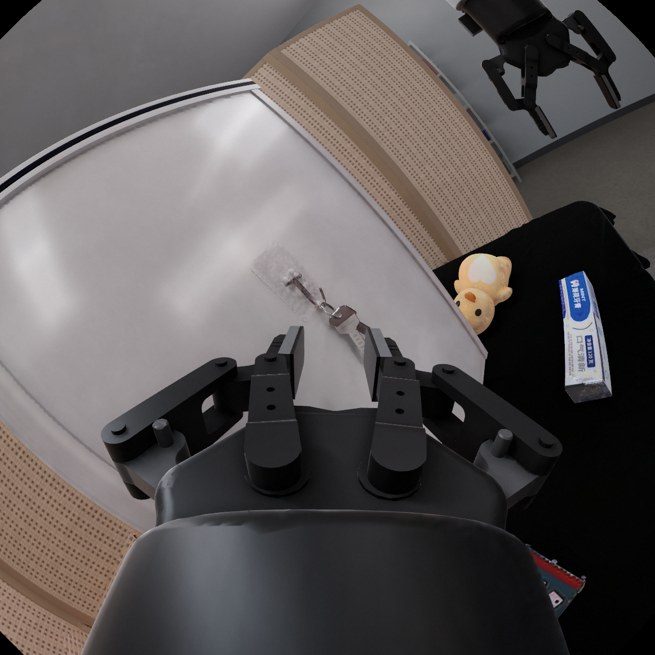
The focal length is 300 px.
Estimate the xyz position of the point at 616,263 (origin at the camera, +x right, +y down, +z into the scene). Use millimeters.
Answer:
(540, -123, 366)

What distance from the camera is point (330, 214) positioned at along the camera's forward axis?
284 mm

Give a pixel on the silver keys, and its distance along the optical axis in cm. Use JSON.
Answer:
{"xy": [342, 323], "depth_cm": 23.9}

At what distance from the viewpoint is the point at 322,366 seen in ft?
0.731

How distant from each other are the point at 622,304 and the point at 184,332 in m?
0.591

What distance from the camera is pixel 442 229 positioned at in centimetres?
108.1

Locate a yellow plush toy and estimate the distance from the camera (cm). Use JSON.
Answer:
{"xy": [474, 282], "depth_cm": 56.3}

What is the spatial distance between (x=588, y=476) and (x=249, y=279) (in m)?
0.426

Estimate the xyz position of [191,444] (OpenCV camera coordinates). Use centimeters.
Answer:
(-4.5, 3.9, 8.8)

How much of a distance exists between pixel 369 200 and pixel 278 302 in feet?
0.653

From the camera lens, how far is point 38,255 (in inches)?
4.43

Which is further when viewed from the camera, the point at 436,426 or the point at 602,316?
the point at 602,316

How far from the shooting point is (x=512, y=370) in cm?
44.3

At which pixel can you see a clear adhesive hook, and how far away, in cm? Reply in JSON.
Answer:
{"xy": [286, 269], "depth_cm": 22.7}

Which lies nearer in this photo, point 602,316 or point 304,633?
point 304,633

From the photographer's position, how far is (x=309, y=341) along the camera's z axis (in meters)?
0.222

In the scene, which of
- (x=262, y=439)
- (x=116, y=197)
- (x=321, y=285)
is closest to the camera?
(x=262, y=439)

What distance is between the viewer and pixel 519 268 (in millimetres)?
594

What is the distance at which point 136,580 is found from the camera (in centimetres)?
1.9

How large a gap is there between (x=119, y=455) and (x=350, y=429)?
0.213 feet
